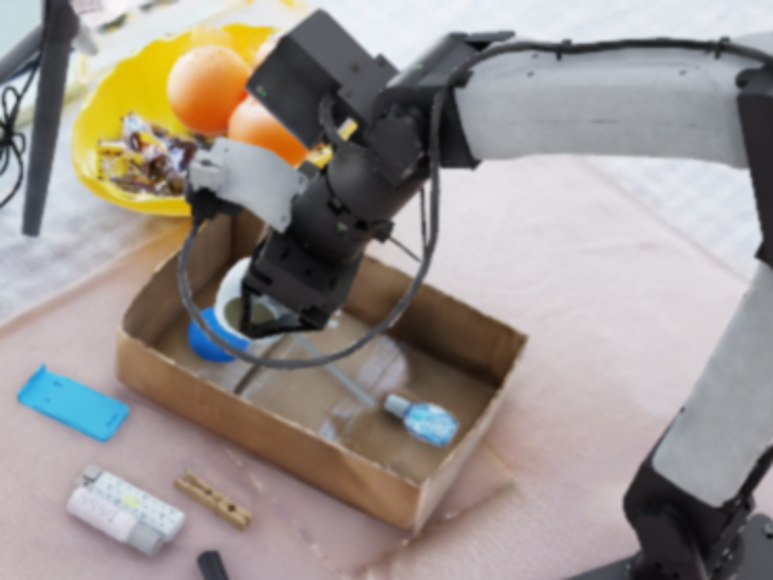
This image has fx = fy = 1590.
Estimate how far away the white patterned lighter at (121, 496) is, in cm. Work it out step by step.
Real span ≈ 8.2 cm
Edges: (83, 475), (178, 528)
Apparent span = √((178 − 83)² + (528 − 475)²) = 109 px
Distance from the camera = focal length × real span / apparent span = 1590 × 8.2 / 109 = 119.6 cm
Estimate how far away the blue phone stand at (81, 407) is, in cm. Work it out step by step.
Real span ≈ 8.1 cm
Edges: (27, 380), (118, 426)
Apparent span = √((118 − 27)² + (426 − 380)²) = 102 px
Distance from the camera = focal length × real span / apparent span = 1590 × 8.1 / 102 = 126.3 cm
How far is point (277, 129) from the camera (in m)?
1.307
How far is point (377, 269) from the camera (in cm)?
122.9
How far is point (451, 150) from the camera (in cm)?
92.8
